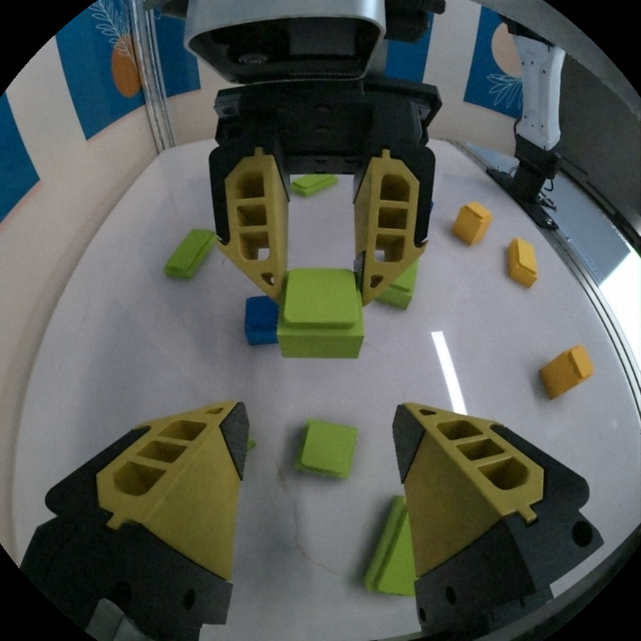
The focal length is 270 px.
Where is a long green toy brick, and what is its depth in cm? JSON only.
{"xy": [198, 250], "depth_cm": 24.7}
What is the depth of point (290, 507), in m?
0.139
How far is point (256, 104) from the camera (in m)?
0.076
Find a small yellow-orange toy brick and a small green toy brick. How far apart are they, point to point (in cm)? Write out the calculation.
Small yellow-orange toy brick: at (577, 361), depth ≈ 14.9 cm
Small green toy brick: at (326, 305), depth ≈ 9.7 cm
Offset across the image ≈ 21.5 cm
Depth offset = 14.9 - 9.7 = 5.2 cm
Straight-line distance = √(offset across the image² + depth offset²) = √(21.5² + 5.2²) = 22.1 cm
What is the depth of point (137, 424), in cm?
16.1
